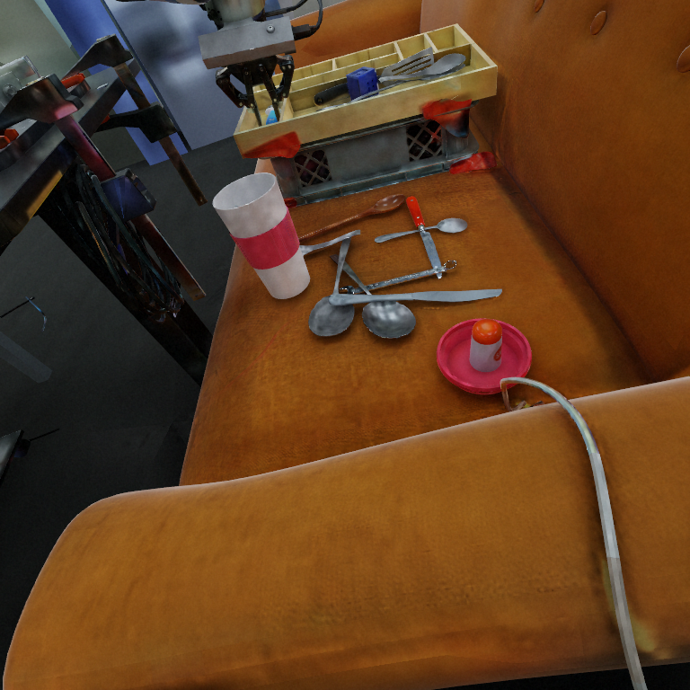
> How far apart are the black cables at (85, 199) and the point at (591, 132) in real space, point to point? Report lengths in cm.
54.7
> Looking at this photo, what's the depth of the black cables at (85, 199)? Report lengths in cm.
39.0
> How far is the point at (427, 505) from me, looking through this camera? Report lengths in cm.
22.0
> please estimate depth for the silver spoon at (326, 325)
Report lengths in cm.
54.4
